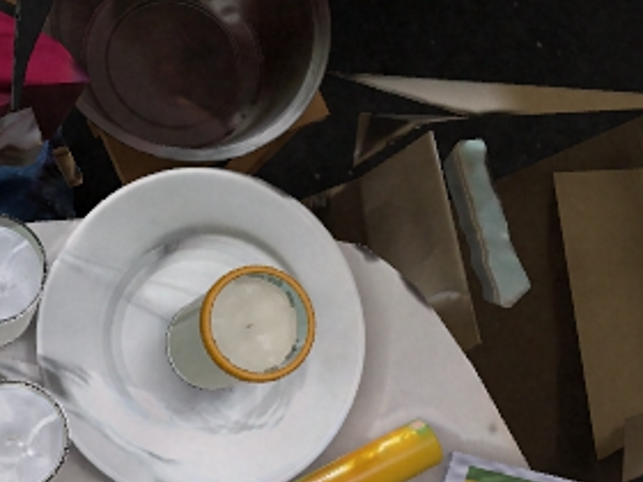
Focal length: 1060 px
I want to know how far the metal pot @ column 205, row 35 is from the camera. -> 1.28 m.
How far does the spot at column 93, row 47 sit from the spot at column 226, row 210? -> 0.51 m.
Does the gap between the lens and the spot at column 327, row 471 exceed 1 m? -> No.
Depth estimate for the spot at column 226, row 210, please. -> 0.81 m.
Give me the depth of the spot at column 501, row 347. -> 1.60 m.
